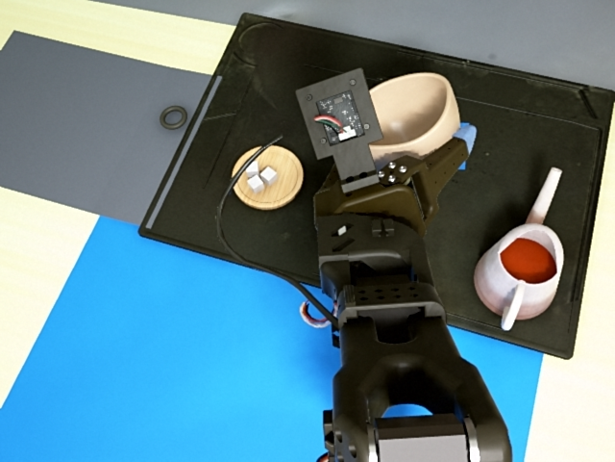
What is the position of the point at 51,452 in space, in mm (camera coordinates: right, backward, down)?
(-188, -479, 163)

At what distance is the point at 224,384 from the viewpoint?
49.3 cm

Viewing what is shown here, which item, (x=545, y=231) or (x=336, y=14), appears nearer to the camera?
(x=545, y=231)

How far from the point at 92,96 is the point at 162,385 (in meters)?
0.290

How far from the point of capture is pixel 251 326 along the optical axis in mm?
512

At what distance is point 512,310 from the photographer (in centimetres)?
45.2

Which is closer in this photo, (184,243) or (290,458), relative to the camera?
(290,458)

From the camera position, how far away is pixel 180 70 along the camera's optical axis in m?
0.626

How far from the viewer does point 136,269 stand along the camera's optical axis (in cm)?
53.9

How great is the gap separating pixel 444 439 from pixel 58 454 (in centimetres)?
35.9

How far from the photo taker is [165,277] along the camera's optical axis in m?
0.534

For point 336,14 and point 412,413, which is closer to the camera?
point 412,413

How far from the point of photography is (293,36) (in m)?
0.634

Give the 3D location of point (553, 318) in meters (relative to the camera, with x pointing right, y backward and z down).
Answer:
(0.188, -0.498, 0.067)

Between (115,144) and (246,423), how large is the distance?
0.280m

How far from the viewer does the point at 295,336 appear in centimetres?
50.7

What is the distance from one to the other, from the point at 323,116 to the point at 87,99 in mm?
317
